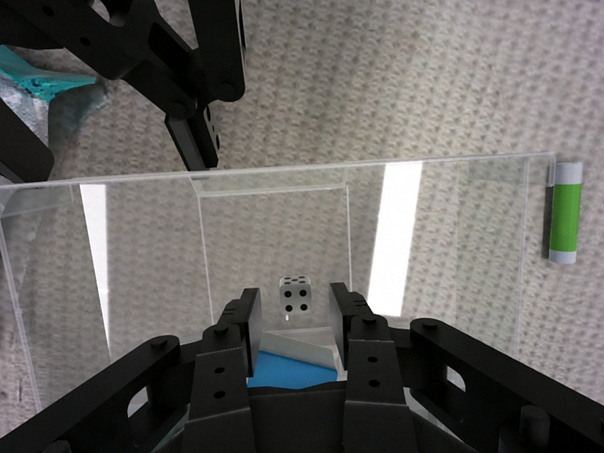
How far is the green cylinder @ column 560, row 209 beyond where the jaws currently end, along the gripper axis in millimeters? 85
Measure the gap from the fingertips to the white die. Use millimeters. 13
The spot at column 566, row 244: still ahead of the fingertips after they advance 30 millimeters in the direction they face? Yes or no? Yes.
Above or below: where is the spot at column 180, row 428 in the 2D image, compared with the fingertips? Below.
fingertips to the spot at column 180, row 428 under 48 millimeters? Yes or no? No.
